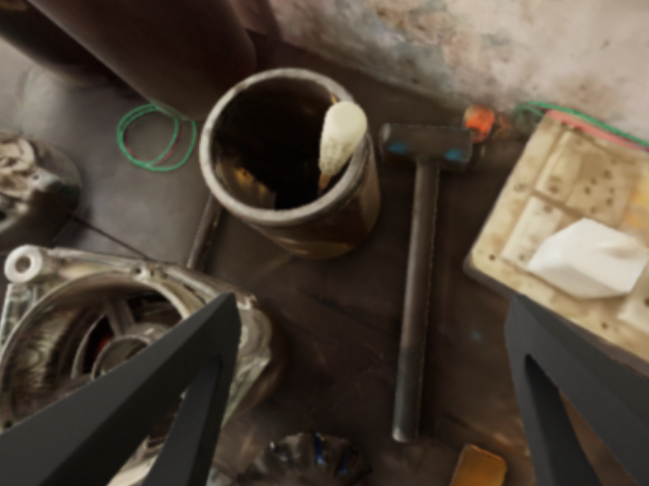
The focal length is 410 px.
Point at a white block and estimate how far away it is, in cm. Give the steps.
Location: (593, 245)
Edges: (550, 237), (634, 283)
Size in pixels = √((634 − 550)² + (283 − 237)²) = 96 px
Physical size ≈ 6.4 cm
Depth = focal length × physical size ÷ size in pixels = 410 × 6.4 ÷ 96 = 27.3 cm
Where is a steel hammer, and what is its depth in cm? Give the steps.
Location: (432, 150)
Edges: (407, 442), (426, 126)
Size in pixels = √((426 − 407)² + (442 − 126)²) = 317 px
Physical size ≈ 27.4 cm
Depth = focal length × physical size ÷ size in pixels = 410 × 27.4 ÷ 317 = 35.4 cm
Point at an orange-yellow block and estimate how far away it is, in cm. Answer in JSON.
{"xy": [480, 477], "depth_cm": 33.0}
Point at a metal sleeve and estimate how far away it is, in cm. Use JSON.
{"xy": [239, 142], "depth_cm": 31.6}
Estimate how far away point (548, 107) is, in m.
0.356
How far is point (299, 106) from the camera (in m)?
0.326
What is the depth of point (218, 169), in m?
0.280
